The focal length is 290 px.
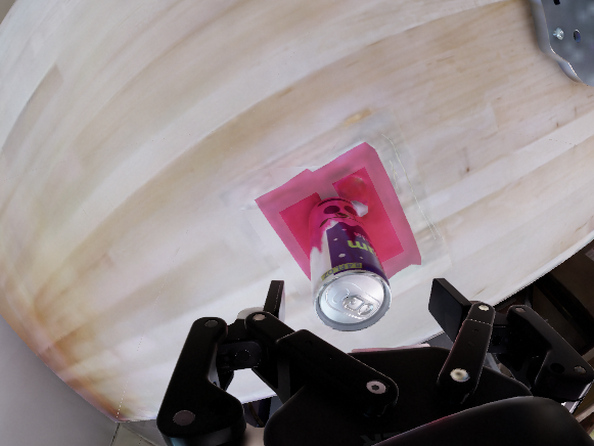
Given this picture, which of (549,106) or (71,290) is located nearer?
(549,106)

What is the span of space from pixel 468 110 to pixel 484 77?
43 millimetres

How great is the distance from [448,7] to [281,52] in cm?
17.4

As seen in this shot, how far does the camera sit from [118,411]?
1.745 feet

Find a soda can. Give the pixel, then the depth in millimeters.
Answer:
(347, 287), 175 millimeters

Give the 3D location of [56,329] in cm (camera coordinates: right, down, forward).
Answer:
(-48.0, 20.3, 41.0)

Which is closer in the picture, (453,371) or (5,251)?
(453,371)

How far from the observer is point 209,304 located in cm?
35.7

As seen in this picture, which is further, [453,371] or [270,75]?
[270,75]

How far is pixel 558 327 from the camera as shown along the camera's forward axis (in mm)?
889

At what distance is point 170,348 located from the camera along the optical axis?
400mm

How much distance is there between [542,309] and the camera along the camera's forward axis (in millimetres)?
1031

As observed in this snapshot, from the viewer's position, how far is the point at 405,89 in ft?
0.805

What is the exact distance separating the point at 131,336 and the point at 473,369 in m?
0.480

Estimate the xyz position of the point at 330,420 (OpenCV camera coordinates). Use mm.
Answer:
(8, 50, 62)

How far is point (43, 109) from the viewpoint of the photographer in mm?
248

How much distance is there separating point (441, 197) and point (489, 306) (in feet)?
0.677

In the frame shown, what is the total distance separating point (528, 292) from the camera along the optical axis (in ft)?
4.129
